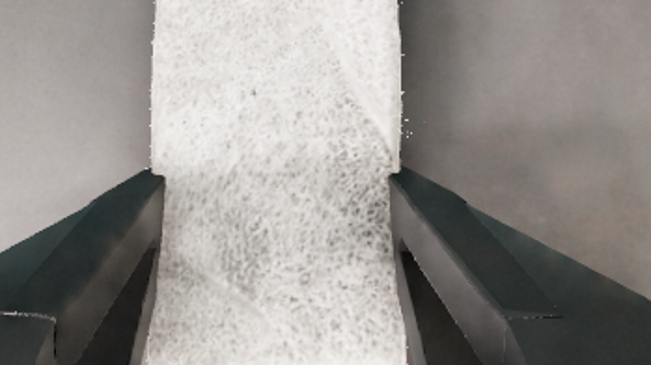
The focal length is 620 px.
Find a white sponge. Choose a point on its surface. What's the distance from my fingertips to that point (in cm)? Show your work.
Where the fingertips would meet: at (276, 178), depth ≈ 15.3 cm
White sponge: at (265, 276), depth ≈ 13.7 cm
Forward = object depth - fingertip depth = 13.7 - 15.3 = -1.6 cm
Right of the fingertips ≈ -0.3 cm
Down from the fingertips ≈ 2.0 cm
Straight-line distance = sqrt(forward^2 + right^2 + down^2) = sqrt((-1.6)^2 + (-0.3)^2 + 2.0^2) = 2.6 cm
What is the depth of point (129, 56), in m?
0.17
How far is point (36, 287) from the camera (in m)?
0.09
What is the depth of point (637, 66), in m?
0.17
